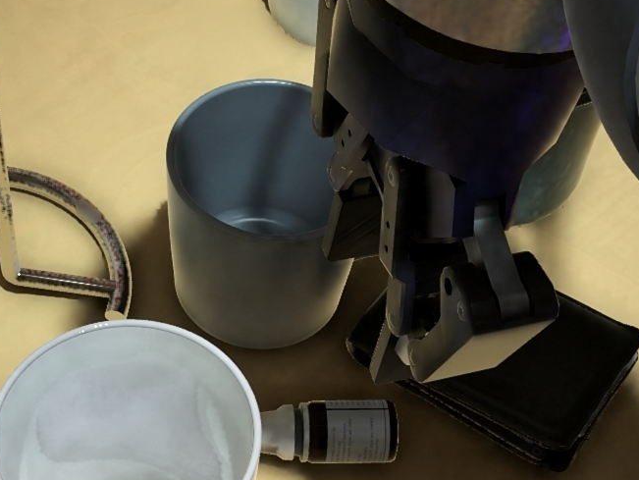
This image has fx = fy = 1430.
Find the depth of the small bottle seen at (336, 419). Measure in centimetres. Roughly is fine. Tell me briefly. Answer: Around 59 cm.
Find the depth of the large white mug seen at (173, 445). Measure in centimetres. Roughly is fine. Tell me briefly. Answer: Around 55 cm.
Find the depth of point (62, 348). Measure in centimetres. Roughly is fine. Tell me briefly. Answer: Around 49 cm.
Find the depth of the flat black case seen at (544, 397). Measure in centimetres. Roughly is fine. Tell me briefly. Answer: Around 60 cm.
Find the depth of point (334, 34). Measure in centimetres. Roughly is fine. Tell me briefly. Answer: Around 39 cm.
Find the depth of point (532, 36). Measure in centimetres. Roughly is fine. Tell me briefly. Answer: Around 34 cm.
